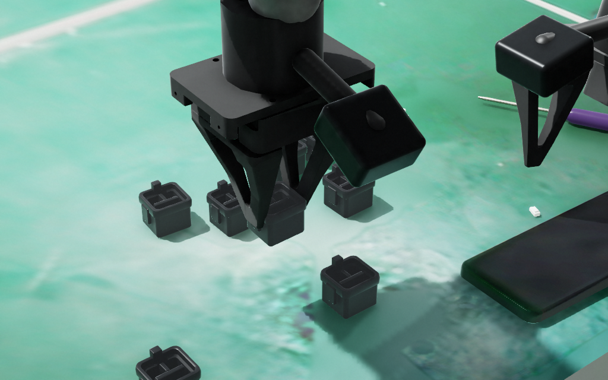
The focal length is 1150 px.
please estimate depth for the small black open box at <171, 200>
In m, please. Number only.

0.80

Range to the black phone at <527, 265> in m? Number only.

0.76

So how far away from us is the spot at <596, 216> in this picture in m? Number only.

0.80

